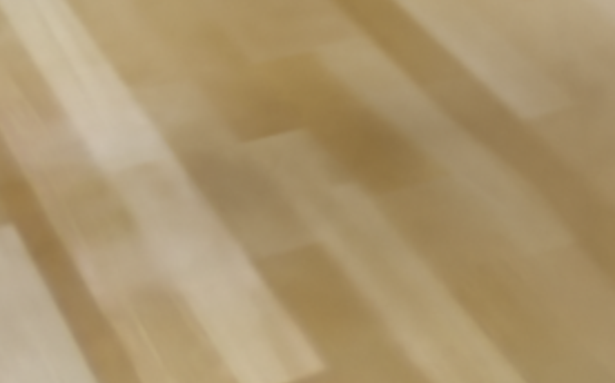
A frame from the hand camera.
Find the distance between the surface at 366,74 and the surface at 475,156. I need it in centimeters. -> Roughly 6.3cm.
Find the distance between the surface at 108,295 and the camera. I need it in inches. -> Roughly 16.7in.
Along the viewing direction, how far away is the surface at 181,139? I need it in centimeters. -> Roughly 49.2cm.
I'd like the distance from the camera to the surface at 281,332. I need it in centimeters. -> Roughly 41.8cm.
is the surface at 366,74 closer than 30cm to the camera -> No.
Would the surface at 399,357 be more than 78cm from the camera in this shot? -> No.
